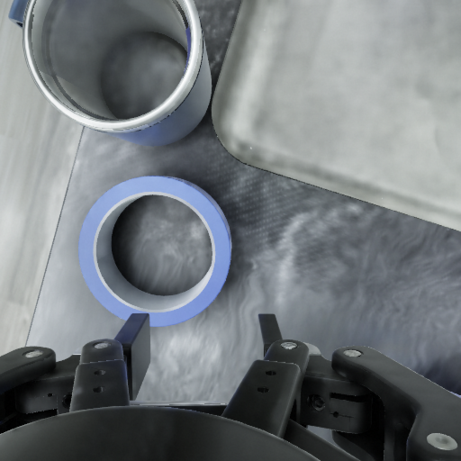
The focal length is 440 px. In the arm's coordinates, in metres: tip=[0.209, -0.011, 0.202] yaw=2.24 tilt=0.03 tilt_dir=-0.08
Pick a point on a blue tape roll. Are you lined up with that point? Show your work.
Blue tape roll: at (181, 309)
Where the gripper would land: (218, 271)
Offset right in the image ≈ -0.026 m
Offset up in the image ≈ -0.027 m
Image right, in the arm's axes = (cos(yaw), sin(yaw)) = (cos(2.24), sin(2.24)) = (-0.620, 0.784)
Image up, in the arm's axes = (-sin(yaw), cos(yaw)) = (-0.784, -0.620)
Move = offset right × image right + offset up × image up = -0.026 × (-0.620, 0.784) + (-0.027) × (-0.784, -0.620) = (0.037, -0.004) m
New position = tip + move = (0.209, -0.011) + (0.037, -0.004) = (0.246, -0.015) m
Distance to move = √(0.037² + (-0.004)²) = 0.037 m
Lined up (within 0.02 m)? 0.037 ≥ 0.02, so no
